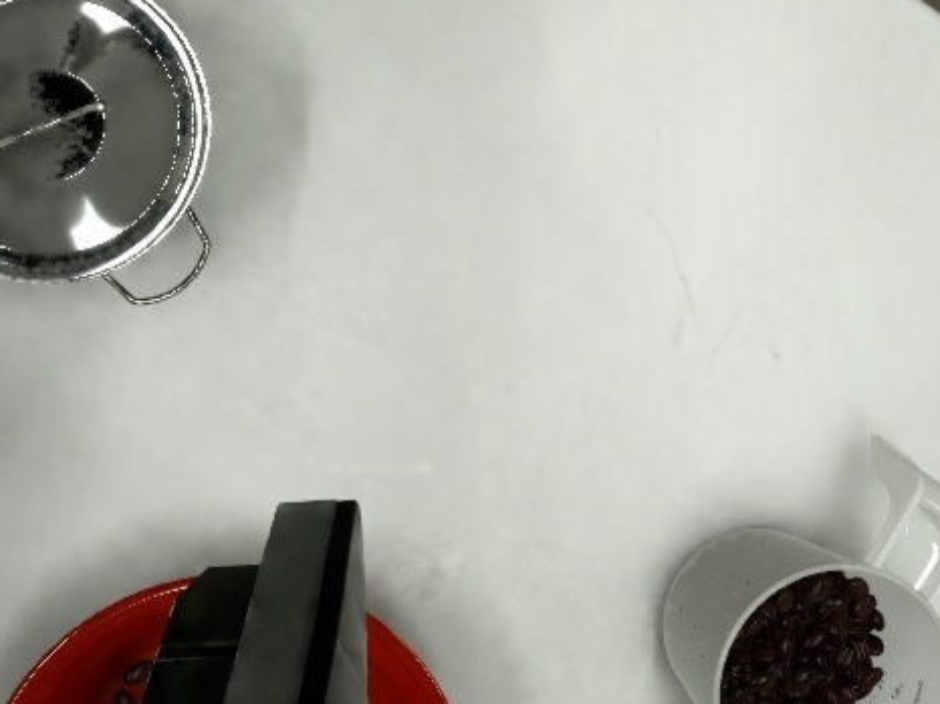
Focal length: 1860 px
Tell me the distance from the viewpoint to point <172, 35>. [meters] Leave out the unit. -> 0.582
Must the end effector translate rightward to align with point <172, 35>? (yes/no) -> No
